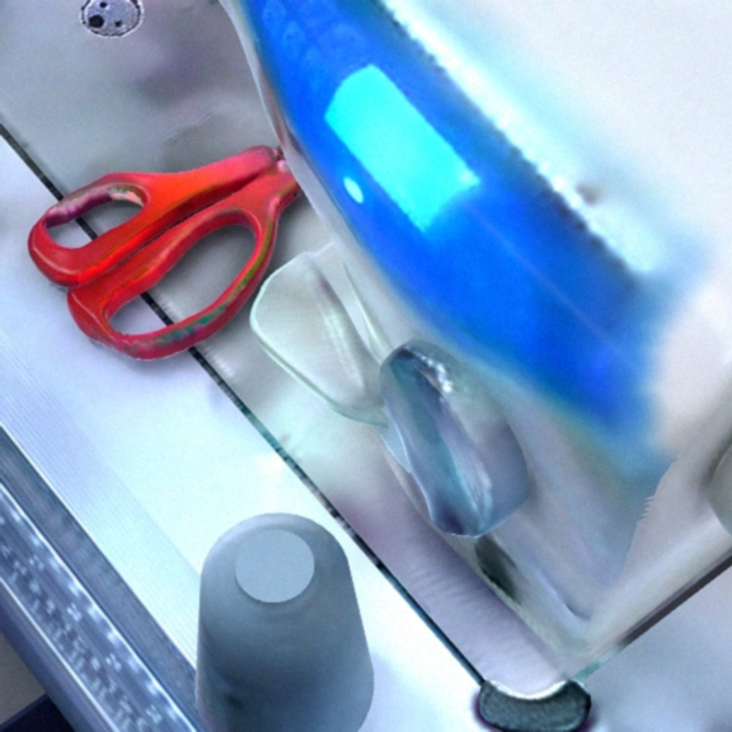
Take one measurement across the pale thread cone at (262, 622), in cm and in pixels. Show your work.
True size ≈ 5.4 cm
Edges: (198, 622), (362, 622)
Size in pixels = 362 − 198 = 164 px
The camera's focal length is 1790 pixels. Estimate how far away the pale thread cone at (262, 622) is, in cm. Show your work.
Depth = focal length × true size ÷ size in pixels = 1790 × 5.4 ÷ 164 = 58.9 cm
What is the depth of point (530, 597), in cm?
65.7
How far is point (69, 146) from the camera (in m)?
0.766
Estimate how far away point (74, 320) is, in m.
0.716
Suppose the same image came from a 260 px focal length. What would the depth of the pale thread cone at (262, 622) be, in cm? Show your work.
Depth = focal length × true size ÷ size in pixels = 260 × 5.4 ÷ 164 = 8.6 cm
